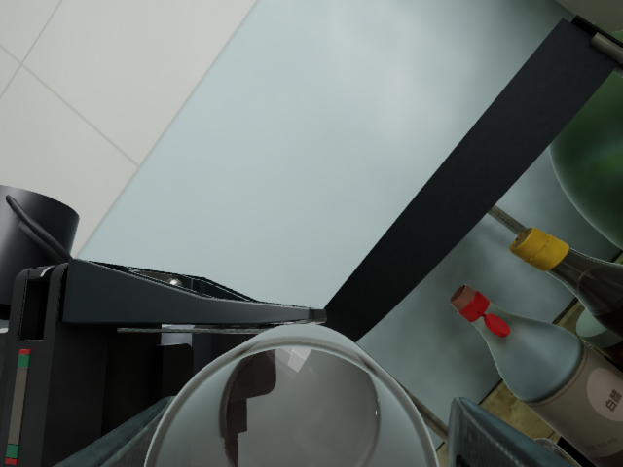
The black corner rack at (x=448, y=192) appears at a camera distance of 277 millimeters.
The distance from the camera to the bottle at (x=562, y=359) comes out to 350 millimeters.
The depth at pixel (x=428, y=390) is 539 millimeters.
The distance from the camera to pixel (x=103, y=218) comes out to 643 millimeters.
Along the optical axis, pixel (x=18, y=172) lies beyond pixel (x=617, y=89) by 378 millimeters.
Weighing pixel (x=604, y=203) against pixel (x=291, y=304) for camera distance, the nearer is pixel (x=604, y=203).
